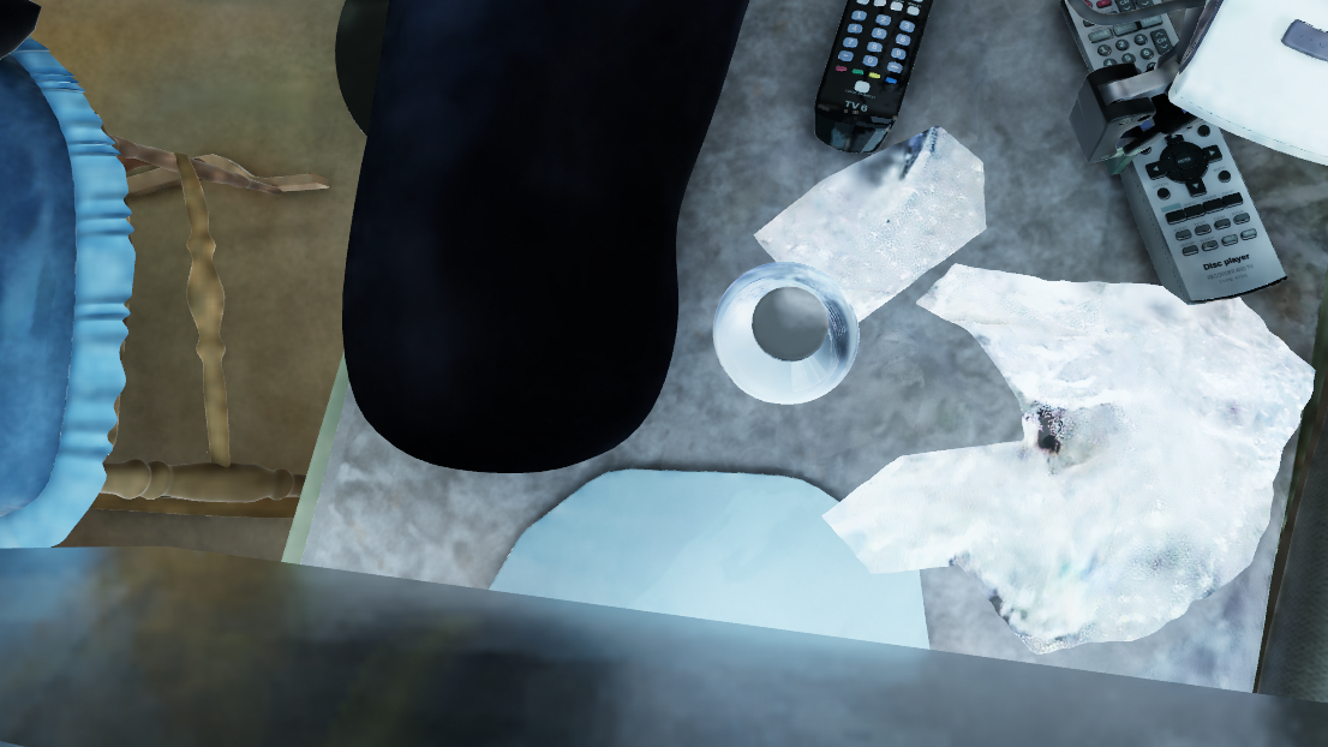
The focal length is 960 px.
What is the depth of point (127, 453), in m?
1.218
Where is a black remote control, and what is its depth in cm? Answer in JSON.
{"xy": [862, 77], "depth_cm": 55.0}
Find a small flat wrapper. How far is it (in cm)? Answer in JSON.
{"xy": [932, 204], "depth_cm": 55.5}
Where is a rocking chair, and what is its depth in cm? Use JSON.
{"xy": [277, 495], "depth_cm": 101.9}
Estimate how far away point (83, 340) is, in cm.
74.3
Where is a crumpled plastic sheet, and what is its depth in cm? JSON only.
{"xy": [1117, 537], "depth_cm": 50.0}
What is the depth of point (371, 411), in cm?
44.6
